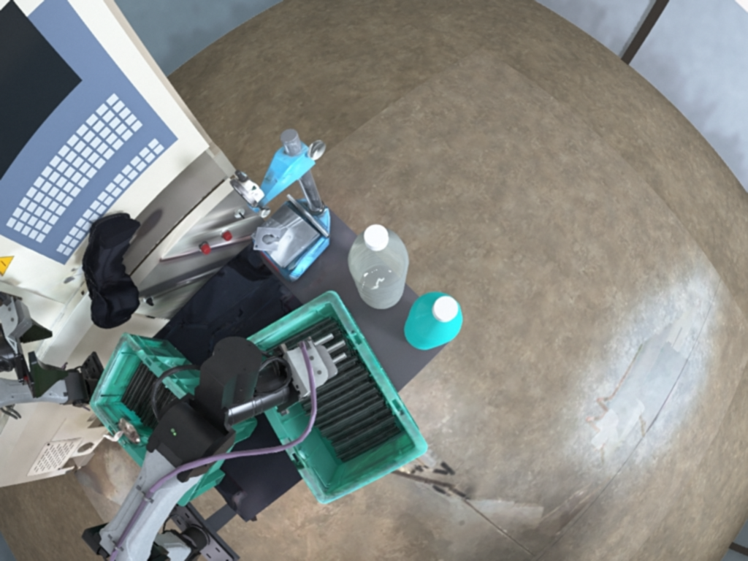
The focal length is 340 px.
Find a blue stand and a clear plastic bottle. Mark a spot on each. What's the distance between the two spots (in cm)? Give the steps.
Blue stand: pixel (279, 175), depth ≈ 51.8 cm
Clear plastic bottle: pixel (380, 282), depth ≈ 49.7 cm
Offset across the image ≈ 23.4 cm
Depth offset = 51.8 - 49.7 = 2.1 cm
Total distance = √(offset across the image² + depth offset²) = √(23.4² + 2.1²) = 23.5 cm
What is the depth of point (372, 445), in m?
0.624
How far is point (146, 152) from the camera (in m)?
0.457
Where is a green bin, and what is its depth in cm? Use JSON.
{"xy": [119, 380], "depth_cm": 58.9}
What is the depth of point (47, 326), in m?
0.619
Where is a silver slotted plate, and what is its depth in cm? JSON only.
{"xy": [274, 231], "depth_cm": 69.4}
